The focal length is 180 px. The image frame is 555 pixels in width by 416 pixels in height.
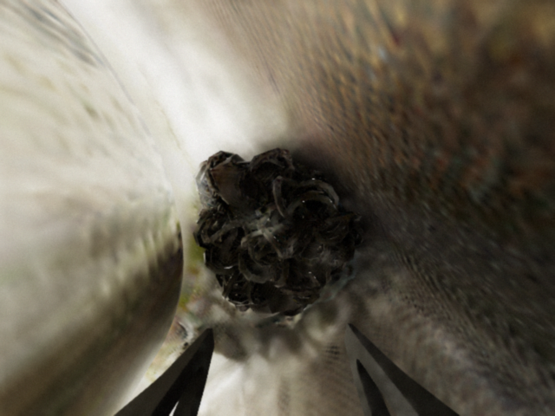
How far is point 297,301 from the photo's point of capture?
0.125 metres

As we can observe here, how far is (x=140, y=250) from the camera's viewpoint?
75 millimetres

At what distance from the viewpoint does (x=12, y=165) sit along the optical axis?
0.042m

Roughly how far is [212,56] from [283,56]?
59 mm

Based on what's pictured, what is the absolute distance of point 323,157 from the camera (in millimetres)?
104

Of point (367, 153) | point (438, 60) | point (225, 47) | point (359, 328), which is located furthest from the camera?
point (359, 328)

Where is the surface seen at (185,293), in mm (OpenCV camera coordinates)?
(-82, 76, 156)

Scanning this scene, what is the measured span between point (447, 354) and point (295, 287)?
86 millimetres

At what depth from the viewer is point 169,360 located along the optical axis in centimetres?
17.2

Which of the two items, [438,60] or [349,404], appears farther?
[349,404]

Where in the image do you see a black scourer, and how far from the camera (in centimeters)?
(249, 248), 10.7 centimeters

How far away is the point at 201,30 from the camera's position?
9.4 cm

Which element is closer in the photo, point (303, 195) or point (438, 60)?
point (438, 60)

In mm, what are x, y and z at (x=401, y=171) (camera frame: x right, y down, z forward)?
(39, -11, 55)

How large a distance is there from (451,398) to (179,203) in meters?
0.195

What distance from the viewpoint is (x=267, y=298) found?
0.410ft

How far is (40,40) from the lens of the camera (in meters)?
0.056

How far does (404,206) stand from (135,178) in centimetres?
11.3
